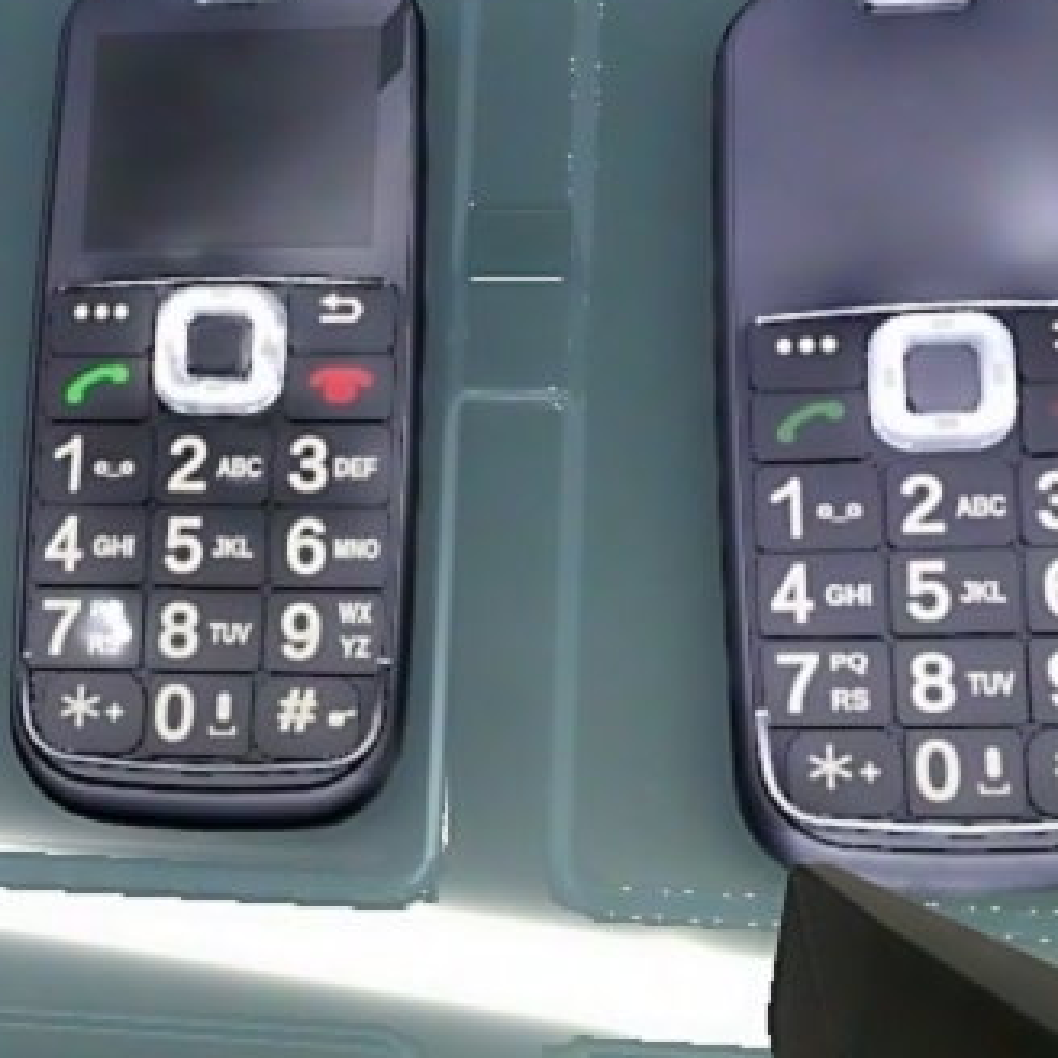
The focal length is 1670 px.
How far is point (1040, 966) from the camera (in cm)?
8.7
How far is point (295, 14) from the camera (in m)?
0.230
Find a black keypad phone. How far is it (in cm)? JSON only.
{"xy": [162, 482], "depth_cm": 22.0}
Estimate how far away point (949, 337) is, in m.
0.209
